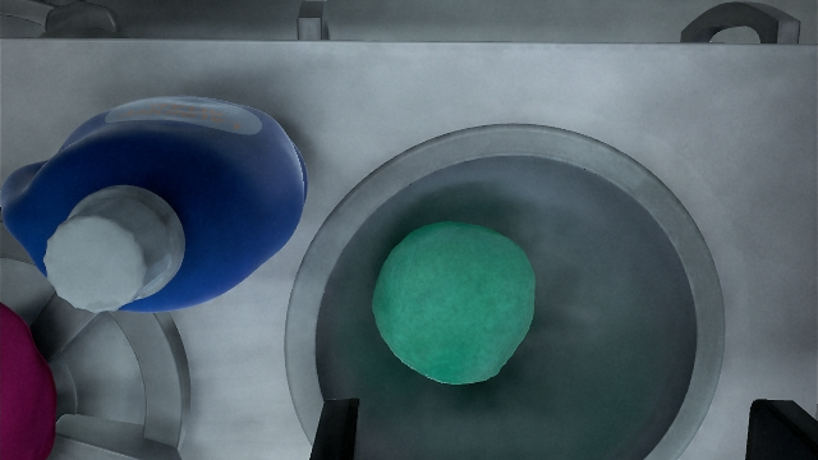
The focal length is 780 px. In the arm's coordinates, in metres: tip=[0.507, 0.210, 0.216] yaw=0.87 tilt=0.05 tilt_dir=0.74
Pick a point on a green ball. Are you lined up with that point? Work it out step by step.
Green ball: pixel (449, 309)
Going straight down, the gripper lands at: (464, 261)
Gap right in the picture ≈ -0.006 m
Gap up in the picture ≈ -0.017 m
Picture right, in the arm's axes = (cos(yaw), sin(yaw)) = (cos(0.87), sin(0.87)) = (0.645, 0.764)
Picture up, in the arm's axes = (-sin(yaw), cos(yaw)) = (-0.764, 0.645)
Move = gap right * picture right + gap up * picture up = -0.006 * (0.645, 0.764) + (-0.017) * (-0.764, 0.645) = (0.009, -0.016) m
New position = tip + move = (0.507, 0.210) + (0.009, -0.016) = (0.516, 0.194) m
Length of the move = sqrt(0.009^2 + (-0.016)^2) = 0.018 m
Lined up (within 0.02 m)? 0.018 < 0.02, so yes
